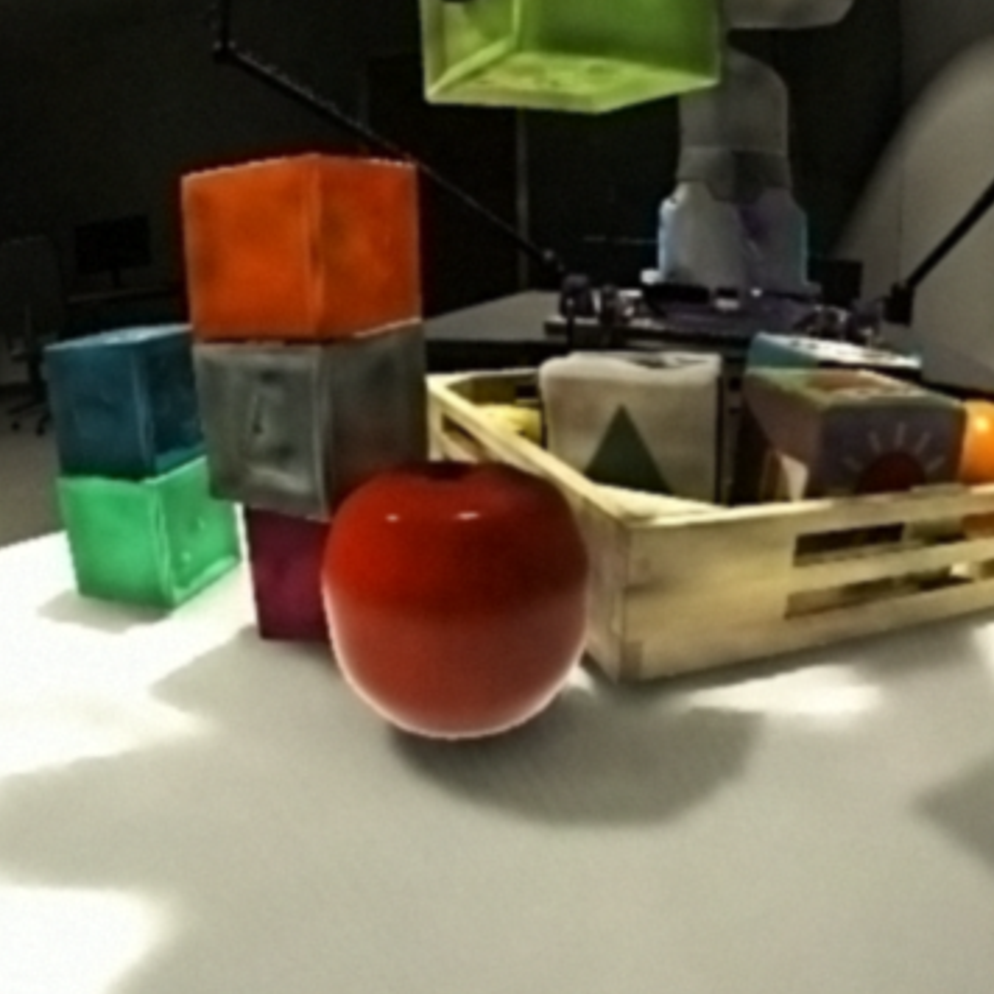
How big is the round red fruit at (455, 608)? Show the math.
Actual span ≈ 7.7 cm
Opposite edges: (455, 461), (455, 736)
Apparent span = 736 - 461 = 275 px
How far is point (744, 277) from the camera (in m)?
0.69
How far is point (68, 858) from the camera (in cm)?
18.2
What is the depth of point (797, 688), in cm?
24.7
